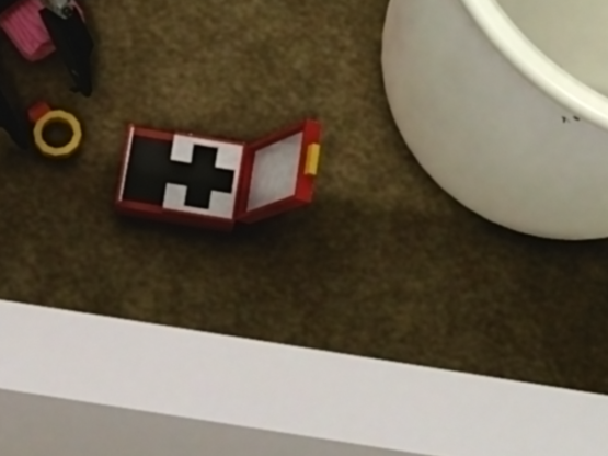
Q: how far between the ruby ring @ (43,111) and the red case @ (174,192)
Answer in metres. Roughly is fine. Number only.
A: 0.09
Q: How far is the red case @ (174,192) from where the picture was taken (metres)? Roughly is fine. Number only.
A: 0.88
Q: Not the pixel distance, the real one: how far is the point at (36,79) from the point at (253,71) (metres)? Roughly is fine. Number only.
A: 0.12
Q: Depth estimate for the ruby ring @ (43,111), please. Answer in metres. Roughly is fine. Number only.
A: 0.90
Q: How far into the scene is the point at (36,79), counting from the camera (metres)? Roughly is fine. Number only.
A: 0.91
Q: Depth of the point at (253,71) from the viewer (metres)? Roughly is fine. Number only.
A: 0.93
